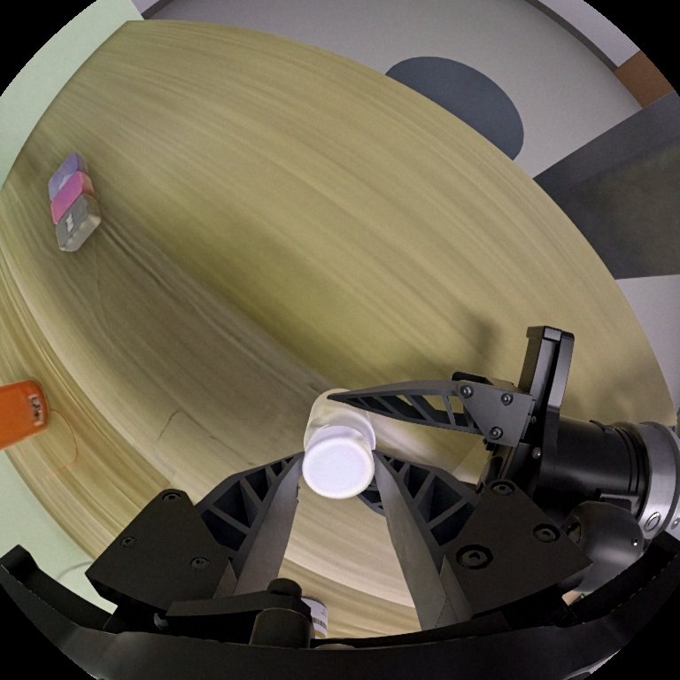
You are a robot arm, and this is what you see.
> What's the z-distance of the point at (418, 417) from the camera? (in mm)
It's 119 millimetres away.
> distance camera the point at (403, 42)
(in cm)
I'd estimate 78.8 centimetres.
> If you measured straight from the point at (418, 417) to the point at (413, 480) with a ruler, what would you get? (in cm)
Roughly 3.8 centimetres in a straight line.
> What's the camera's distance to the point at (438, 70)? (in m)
Maybe 0.394 metres.
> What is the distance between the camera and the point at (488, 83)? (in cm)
About 39.6 centimetres.
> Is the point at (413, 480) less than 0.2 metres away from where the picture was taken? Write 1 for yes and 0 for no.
1
